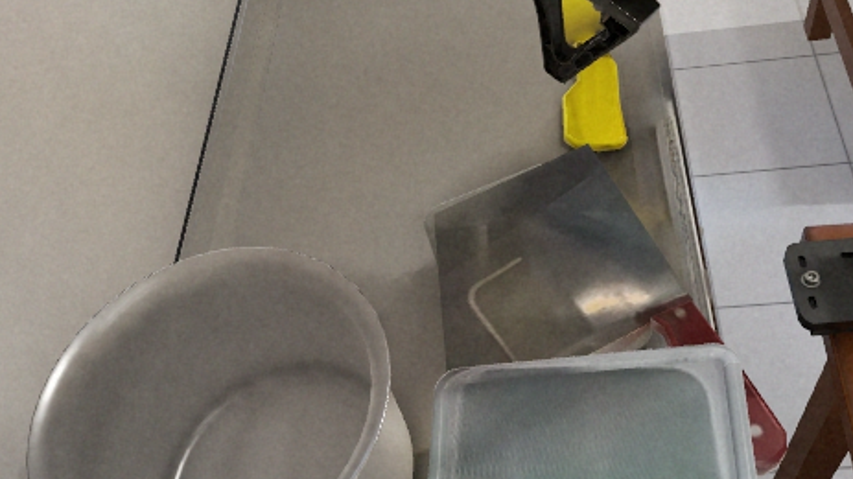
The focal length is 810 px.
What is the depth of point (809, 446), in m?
0.811
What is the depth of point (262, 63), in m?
0.741
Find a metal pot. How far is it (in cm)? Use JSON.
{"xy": [238, 432], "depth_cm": 54.2}
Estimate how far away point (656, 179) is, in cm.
60.4
